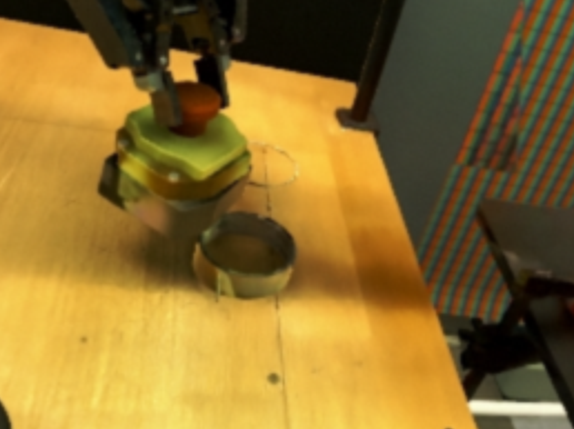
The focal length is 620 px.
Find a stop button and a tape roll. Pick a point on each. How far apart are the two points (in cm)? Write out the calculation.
Stop button: at (201, 154), depth ≈ 43.5 cm
Tape roll: at (256, 283), depth ≈ 49.1 cm
Gap in the image plane ≈ 10.5 cm
Depth gap = 49.1 - 43.5 = 5.6 cm
Total distance = sqrt(gap in the image plane^2 + depth gap^2) = sqrt(10.5^2 + 5.6^2) = 11.9 cm
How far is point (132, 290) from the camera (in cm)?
47.6
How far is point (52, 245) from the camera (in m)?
0.492
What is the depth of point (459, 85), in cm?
121.6
